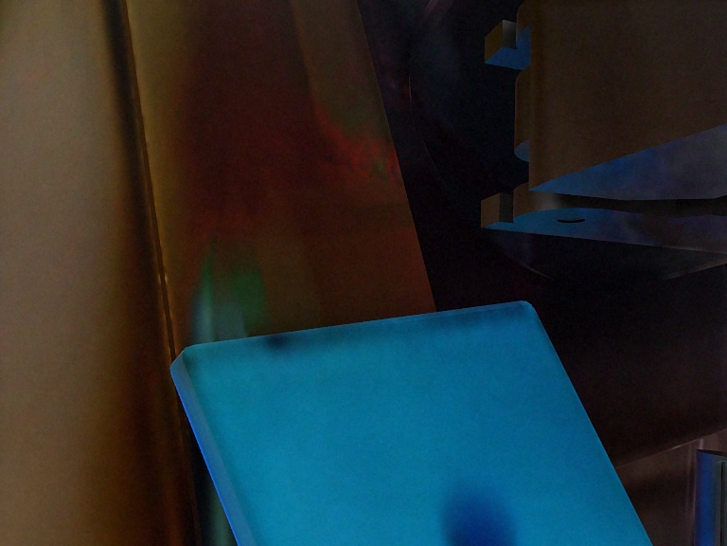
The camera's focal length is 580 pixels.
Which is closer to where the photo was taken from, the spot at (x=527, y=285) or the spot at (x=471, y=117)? spot at (x=471, y=117)
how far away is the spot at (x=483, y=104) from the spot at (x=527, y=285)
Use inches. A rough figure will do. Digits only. 3
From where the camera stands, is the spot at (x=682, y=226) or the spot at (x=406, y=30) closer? spot at (x=682, y=226)
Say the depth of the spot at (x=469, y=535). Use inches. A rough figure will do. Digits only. 5
